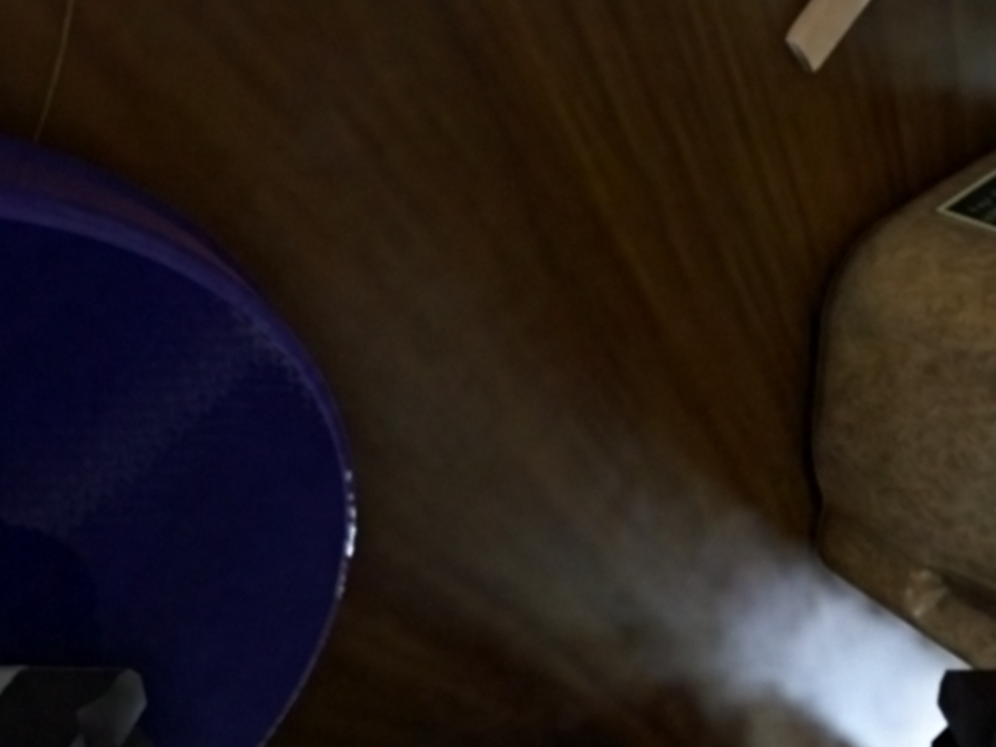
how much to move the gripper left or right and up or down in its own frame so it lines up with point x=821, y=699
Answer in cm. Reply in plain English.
The sideways and vertical offset from the gripper's axis to point x=821, y=699 is 8.2 cm to the right and 13.2 cm down.
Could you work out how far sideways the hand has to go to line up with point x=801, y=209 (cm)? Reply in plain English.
Measured sideways from the fingers, the position of point x=801, y=209 is 4.7 cm to the right.
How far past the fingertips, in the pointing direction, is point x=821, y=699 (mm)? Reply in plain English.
Point x=821, y=699 lies ahead of the gripper tips, along the gripper axis, by 161 mm.
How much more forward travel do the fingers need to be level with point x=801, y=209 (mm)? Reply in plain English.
Measured along the approach axis, the fingertips are short of point x=801, y=209 by 97 mm.
